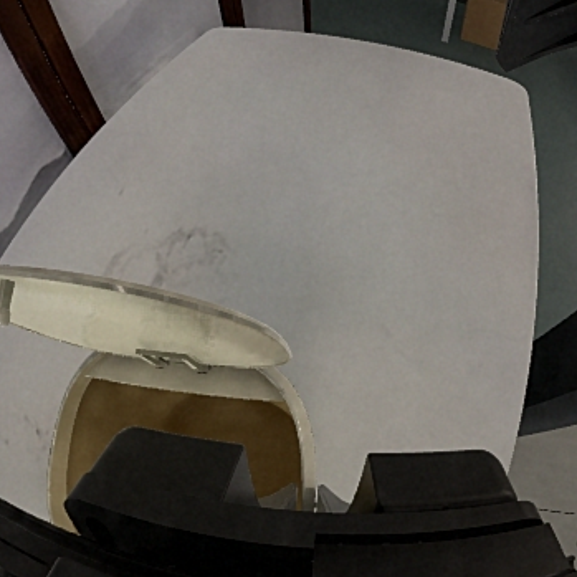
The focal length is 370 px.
Question: I'd like to know which is nearer the camera: the spot at (40, 159) or the spot at (496, 147).
Answer: spot at (496, 147)

Question: Which is the closer of the two, the spot at (306, 271) or the spot at (192, 351)?
Answer: spot at (192, 351)

Question: Identify whichever of the spot at (338, 176) and the spot at (78, 419) lies farther from the camera.
Answer: spot at (338, 176)

